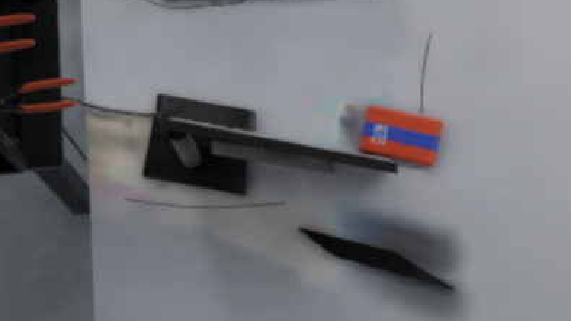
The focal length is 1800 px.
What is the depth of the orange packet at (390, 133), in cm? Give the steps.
Physical size ≈ 15.0 cm
Opposite edges: (363, 127), (438, 144)
Size in the image = √((438 − 363)² + (144 − 127)²) = 77 px
Depth = focal length × physical size ÷ size in the image = 1800 × 15.0 ÷ 77 = 350.6 cm
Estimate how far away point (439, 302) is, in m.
3.445
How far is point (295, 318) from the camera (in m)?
3.447
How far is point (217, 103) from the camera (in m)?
3.559
